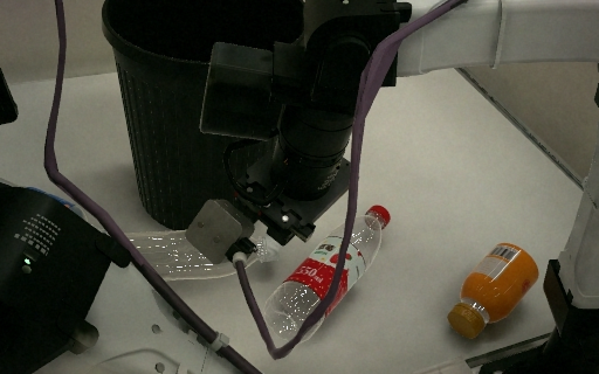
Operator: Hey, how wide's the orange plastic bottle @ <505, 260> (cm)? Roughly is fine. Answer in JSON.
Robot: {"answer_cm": 6}
